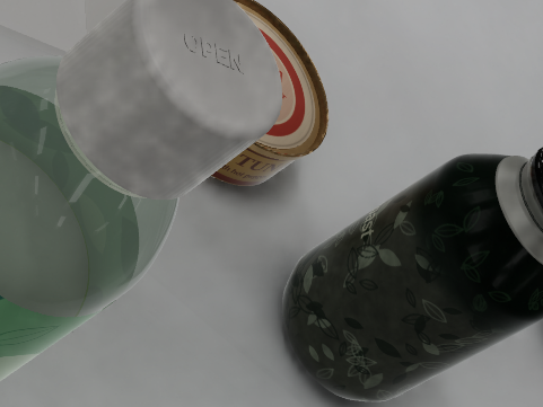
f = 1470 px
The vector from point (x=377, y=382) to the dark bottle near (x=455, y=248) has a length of 7.0 centimetres.
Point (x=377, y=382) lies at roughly 54.0 centimetres from the camera.
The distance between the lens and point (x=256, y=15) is 59.6 centimetres.
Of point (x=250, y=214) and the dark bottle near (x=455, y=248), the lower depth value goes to the dark bottle near (x=455, y=248).
